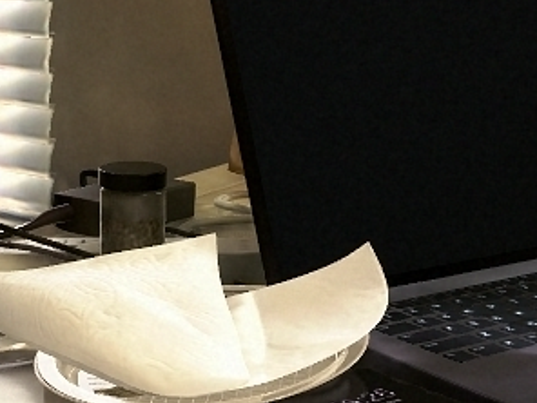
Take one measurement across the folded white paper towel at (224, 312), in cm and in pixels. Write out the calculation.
True size ≈ 20.5 cm
Edges: (13, 338), (388, 292)
Apparent size = √((388 − 13)² + (338 − 292)²) = 378 px
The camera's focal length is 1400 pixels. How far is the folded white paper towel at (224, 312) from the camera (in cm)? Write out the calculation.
Distance = focal length × true size ÷ apparent size = 1400 × 20.5 ÷ 378 = 75.9 cm
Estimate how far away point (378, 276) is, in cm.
75.5
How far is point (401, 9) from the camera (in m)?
0.936
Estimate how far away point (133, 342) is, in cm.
71.5
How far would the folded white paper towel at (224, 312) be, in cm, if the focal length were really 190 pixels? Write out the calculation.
Distance = focal length × true size ÷ apparent size = 190 × 20.5 ÷ 378 = 10.3 cm
